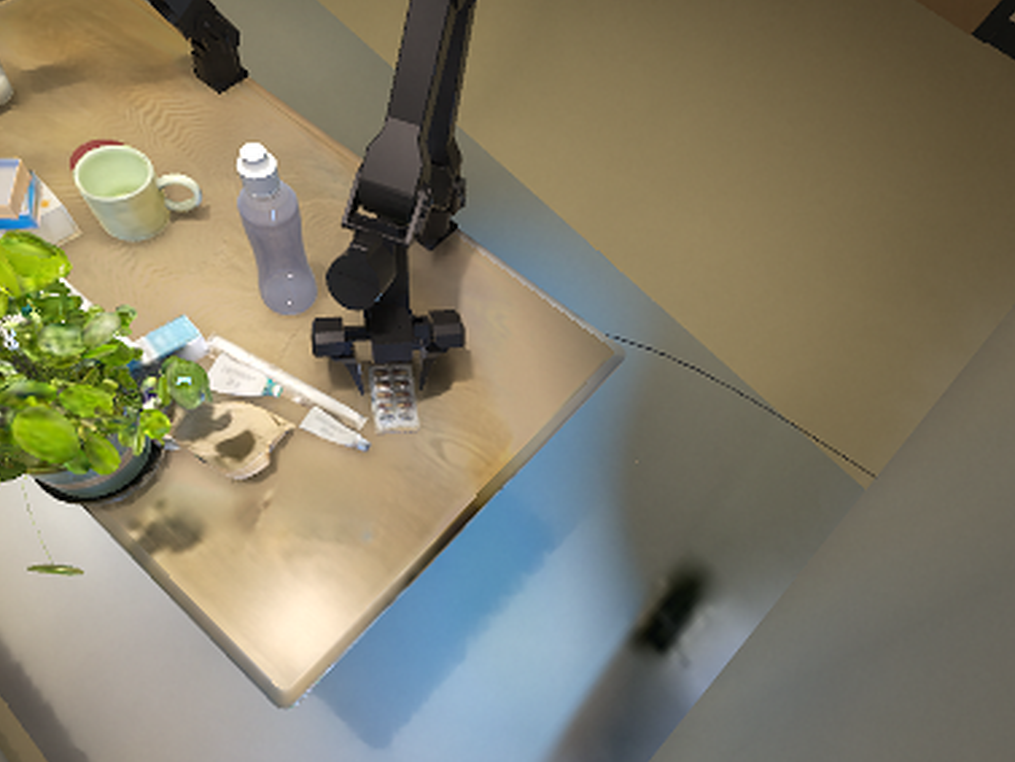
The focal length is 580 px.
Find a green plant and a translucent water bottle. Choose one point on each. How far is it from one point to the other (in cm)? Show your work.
Green plant: pixel (74, 437), depth ≈ 46.3 cm
Translucent water bottle: pixel (292, 273), depth ≈ 74.4 cm
Gap in the image plane ≈ 24.2 cm
Depth gap = 74.4 - 46.3 = 28.1 cm
Straight-line distance = sqrt(gap in the image plane^2 + depth gap^2) = sqrt(24.2^2 + 28.1^2) = 37.1 cm
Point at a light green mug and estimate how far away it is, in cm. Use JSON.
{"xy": [138, 195], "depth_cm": 77.5}
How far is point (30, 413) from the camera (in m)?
0.452
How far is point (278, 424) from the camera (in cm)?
73.8
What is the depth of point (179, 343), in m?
0.737
